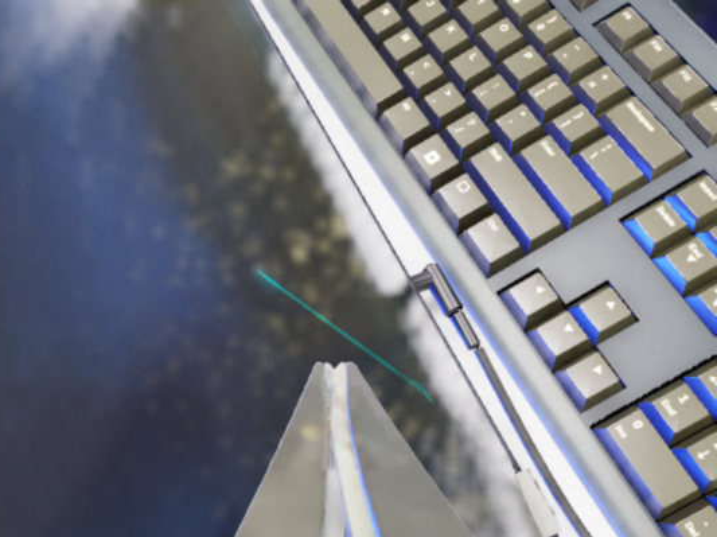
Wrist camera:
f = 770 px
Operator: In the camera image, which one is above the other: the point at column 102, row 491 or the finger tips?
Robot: The finger tips.
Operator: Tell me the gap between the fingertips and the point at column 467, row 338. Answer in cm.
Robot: 21.4cm.
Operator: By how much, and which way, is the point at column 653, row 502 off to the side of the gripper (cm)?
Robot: 12.5cm right.
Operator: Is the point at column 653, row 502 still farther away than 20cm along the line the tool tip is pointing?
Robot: No.
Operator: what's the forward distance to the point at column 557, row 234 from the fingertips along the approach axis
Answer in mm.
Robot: 192mm.
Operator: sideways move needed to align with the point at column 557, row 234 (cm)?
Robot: 10.7cm right.
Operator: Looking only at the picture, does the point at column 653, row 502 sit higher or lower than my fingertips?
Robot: Lower.
